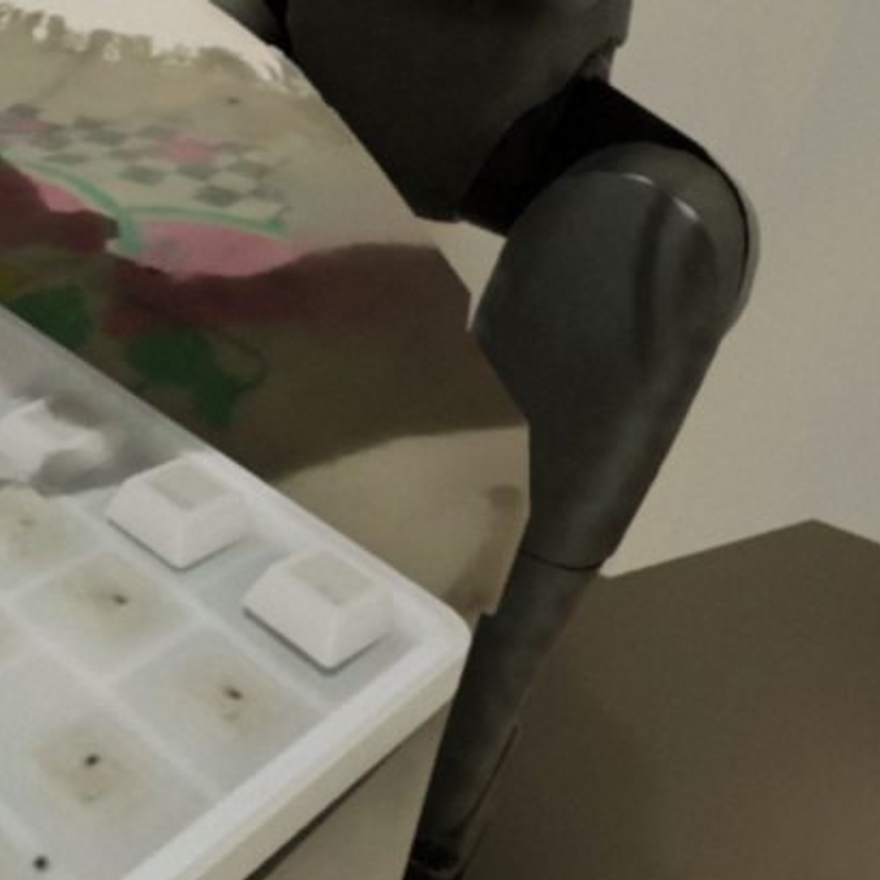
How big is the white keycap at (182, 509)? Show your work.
Actual size ≈ 1.7 cm
Edges: (135, 475), (228, 544)
Apparent size = √((228 − 135)² + (544 − 475)²) = 116 px
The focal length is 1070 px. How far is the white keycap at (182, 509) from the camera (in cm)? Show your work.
Depth = focal length × actual size / apparent size = 1070 × 1.7 / 116 = 15.7 cm
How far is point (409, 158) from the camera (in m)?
0.468
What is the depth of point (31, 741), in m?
0.123
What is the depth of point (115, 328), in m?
0.214
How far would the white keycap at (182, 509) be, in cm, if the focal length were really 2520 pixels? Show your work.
Depth = focal length × actual size / apparent size = 2520 × 1.7 / 116 = 36.9 cm
